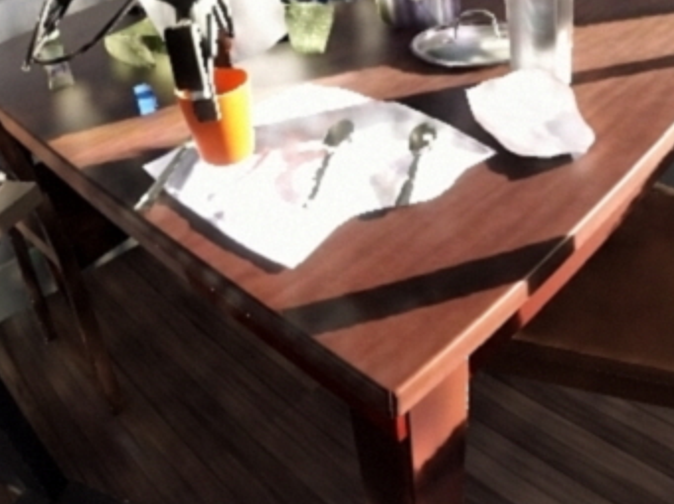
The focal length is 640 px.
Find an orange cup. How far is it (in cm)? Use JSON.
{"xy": [238, 119], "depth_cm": 62.1}
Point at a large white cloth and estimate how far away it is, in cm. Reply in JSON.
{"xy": [293, 125], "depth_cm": 73.9}
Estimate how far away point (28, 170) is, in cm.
109.0
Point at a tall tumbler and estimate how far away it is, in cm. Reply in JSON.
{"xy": [548, 16], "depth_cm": 65.4}
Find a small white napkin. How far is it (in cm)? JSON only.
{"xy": [510, 109], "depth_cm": 66.7}
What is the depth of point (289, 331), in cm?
45.9
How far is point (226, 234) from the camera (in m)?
0.57
